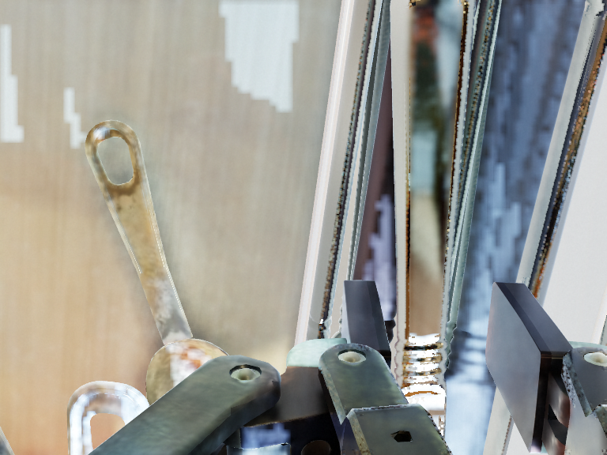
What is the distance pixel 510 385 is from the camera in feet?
0.50

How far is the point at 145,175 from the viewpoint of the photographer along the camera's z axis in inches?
8.16

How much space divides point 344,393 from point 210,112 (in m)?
0.12

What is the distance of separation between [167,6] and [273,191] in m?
0.06

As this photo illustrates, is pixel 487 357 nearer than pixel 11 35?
Yes

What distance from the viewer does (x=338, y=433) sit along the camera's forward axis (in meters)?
0.11

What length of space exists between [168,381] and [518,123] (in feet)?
0.42

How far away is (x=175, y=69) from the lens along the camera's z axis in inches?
7.97

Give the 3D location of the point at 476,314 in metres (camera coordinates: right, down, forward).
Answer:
(0.048, 0.024, 0.199)

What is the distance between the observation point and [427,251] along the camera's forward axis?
0.19 meters

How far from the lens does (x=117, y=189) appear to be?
20.8cm

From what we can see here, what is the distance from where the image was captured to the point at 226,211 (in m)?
0.21

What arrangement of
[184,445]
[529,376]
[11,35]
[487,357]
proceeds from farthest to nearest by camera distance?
1. [11,35]
2. [487,357]
3. [529,376]
4. [184,445]

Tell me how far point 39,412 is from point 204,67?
0.415ft

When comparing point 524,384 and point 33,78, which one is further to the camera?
point 33,78

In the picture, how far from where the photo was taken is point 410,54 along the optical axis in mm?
167

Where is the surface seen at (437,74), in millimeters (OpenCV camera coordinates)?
(31, -36, 169)
